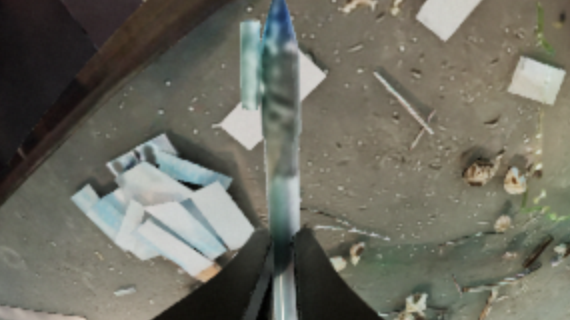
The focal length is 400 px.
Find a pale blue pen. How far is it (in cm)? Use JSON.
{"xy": [265, 75], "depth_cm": 8.7}
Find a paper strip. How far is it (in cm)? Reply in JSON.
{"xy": [191, 175], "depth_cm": 20.8}
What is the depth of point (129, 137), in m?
0.206
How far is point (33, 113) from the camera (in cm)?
43.4
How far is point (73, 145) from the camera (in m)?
0.209
